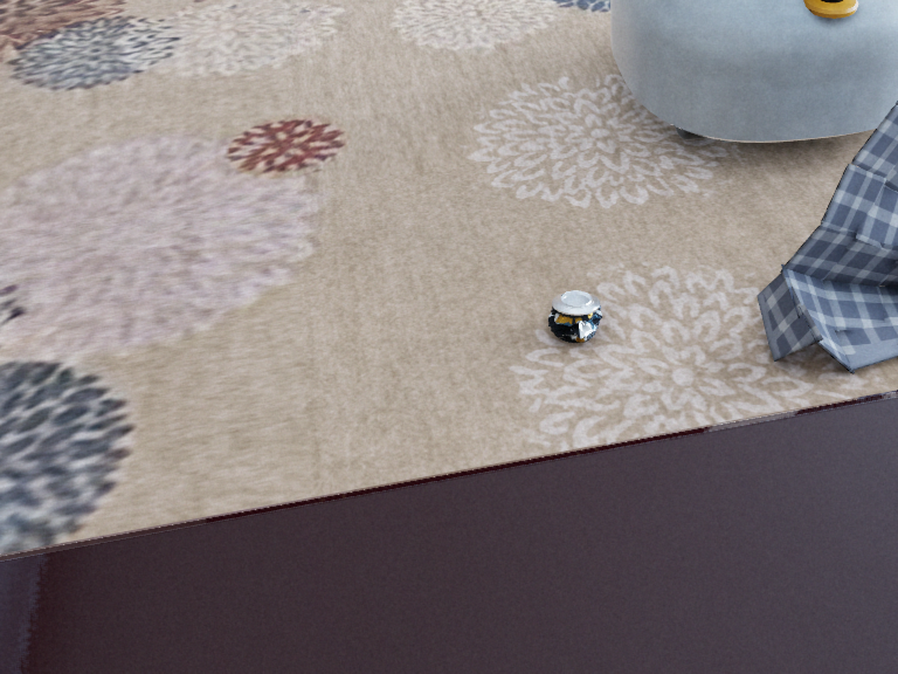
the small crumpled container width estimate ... 7 cm
